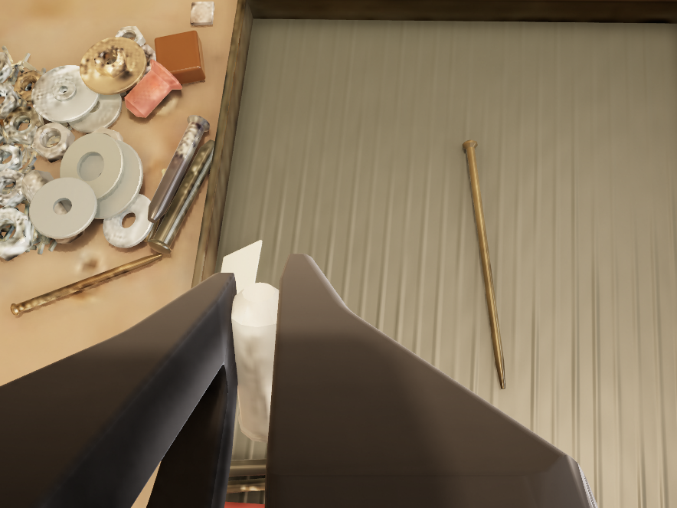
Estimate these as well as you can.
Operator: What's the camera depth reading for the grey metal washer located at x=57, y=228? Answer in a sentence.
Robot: I'd say 26.9cm.
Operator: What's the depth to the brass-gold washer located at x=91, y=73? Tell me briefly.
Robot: 29.4cm from the camera.
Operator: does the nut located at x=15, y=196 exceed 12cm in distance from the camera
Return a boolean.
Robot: True
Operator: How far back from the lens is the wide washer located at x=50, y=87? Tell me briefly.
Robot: Roughly 29.5cm from the viewpoint.
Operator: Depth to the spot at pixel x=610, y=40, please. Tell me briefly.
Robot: Roughly 28.2cm.
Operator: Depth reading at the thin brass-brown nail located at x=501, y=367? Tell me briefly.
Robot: 24.5cm.
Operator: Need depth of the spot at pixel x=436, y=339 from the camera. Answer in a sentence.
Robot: I'd say 25.2cm.
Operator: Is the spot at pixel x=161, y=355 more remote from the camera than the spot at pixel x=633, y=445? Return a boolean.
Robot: False
